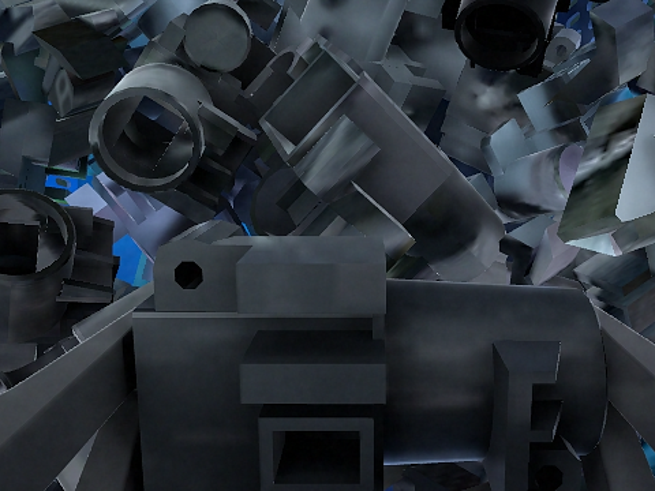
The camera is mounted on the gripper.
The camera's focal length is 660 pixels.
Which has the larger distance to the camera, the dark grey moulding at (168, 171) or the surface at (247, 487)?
the dark grey moulding at (168, 171)
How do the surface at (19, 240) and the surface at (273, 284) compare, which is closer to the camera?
the surface at (273, 284)
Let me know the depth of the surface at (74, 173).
approximately 248 mm
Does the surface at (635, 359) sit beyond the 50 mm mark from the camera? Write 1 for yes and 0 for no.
1
